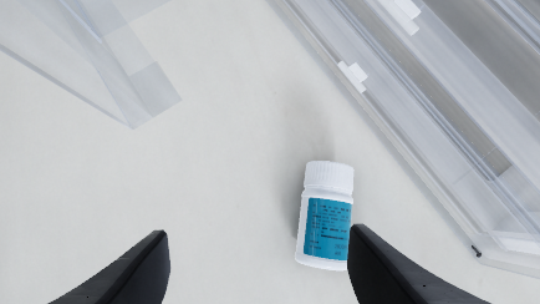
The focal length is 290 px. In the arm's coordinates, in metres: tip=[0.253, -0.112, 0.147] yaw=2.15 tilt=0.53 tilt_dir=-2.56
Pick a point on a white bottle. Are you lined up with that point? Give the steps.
White bottle: at (324, 228)
Where the gripper would land: (260, 228)
Error right in the image ≈ 0.042 m
Error up in the image ≈ 0.002 m
Image right, in the arm's axes = (cos(yaw), sin(yaw)) = (cos(2.15), sin(2.15)) = (-0.547, 0.837)
Image up, in the arm's axes = (-sin(yaw), cos(yaw)) = (-0.837, -0.547)
Move = error right × image right + error up × image up = 0.042 × (-0.547, 0.837) + 0.002 × (-0.837, -0.547) = (-0.025, 0.034) m
Goal = tip + move = (0.253, -0.112) + (-0.025, 0.034) = (0.228, -0.078) m
Length of the move = √((-0.025)² + 0.034²) = 0.042 m
Lined up (within 0.02 m)? 0.042 ≥ 0.02, so no
